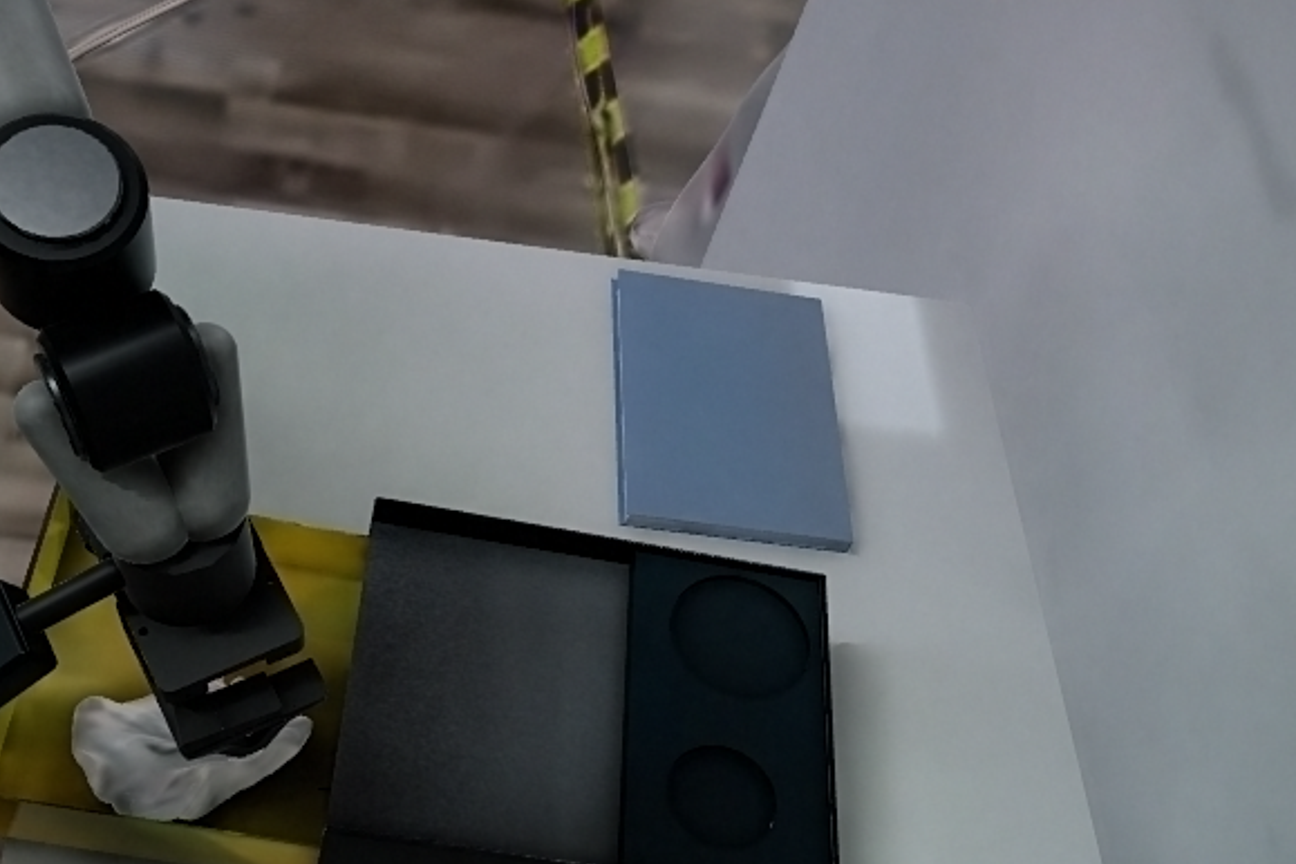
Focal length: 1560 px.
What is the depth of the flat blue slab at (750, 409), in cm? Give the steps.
Real size ≈ 14.9 cm
Edge pixels: (615, 414), (834, 407)
Size in pixels = √((834 - 615)² + (414 - 407)²) = 219 px
Depth = focal length × real size / size in pixels = 1560 × 14.9 / 219 = 106.1 cm
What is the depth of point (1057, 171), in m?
1.022
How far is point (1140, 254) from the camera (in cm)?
91.4
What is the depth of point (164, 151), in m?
2.120
